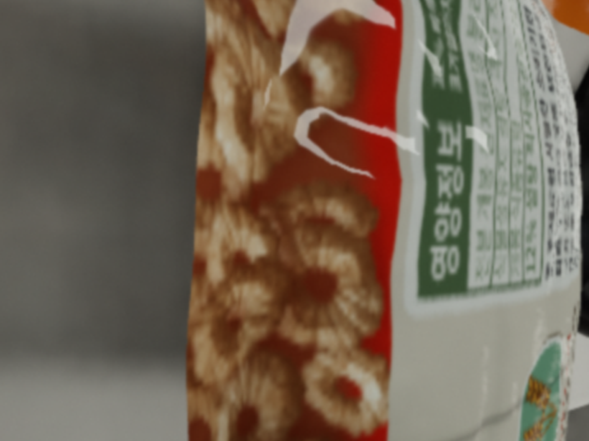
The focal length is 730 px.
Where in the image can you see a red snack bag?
(397, 4)

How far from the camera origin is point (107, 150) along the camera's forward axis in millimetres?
156

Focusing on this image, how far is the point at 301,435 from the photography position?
3.10 inches

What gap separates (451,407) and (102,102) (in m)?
0.10

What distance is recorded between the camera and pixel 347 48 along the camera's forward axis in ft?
0.26

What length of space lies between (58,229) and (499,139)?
0.315 ft

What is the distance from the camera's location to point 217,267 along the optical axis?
68 millimetres

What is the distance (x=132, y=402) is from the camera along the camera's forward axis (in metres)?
0.19

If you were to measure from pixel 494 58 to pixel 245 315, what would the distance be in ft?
0.17

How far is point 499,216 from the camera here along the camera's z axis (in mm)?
99

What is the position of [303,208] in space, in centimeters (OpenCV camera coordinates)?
(0.1, -0.1, 7.7)

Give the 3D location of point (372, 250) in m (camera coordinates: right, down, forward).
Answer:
(0.009, 0.004, 0.083)

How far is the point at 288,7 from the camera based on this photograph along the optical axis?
77 millimetres

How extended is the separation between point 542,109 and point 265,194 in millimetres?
59

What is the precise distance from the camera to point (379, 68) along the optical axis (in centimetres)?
8.3
